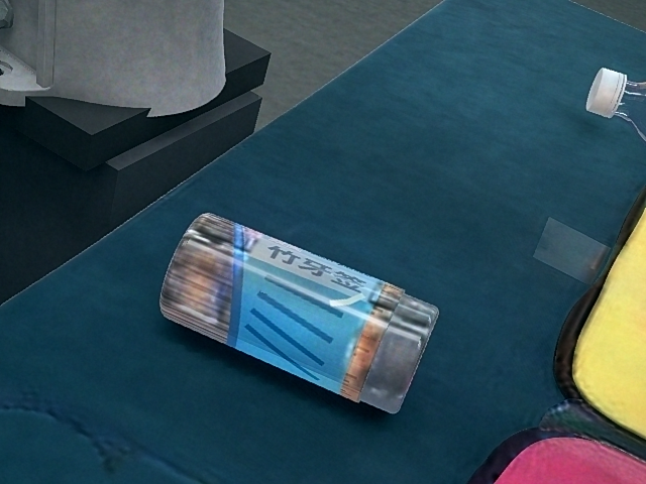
estimated depth of the surface at (x=520, y=118): 77.3 centimeters
the surface at (x=28, y=291) depth estimate: 49.9 centimeters
range to the surface at (x=282, y=333): 46.8 centimeters
sensor-to-surface at (x=535, y=374) distance: 54.4 centimeters
measured depth of the surface at (x=65, y=322): 48.9 centimeters
depth to the surface at (x=499, y=418): 51.0 centimeters
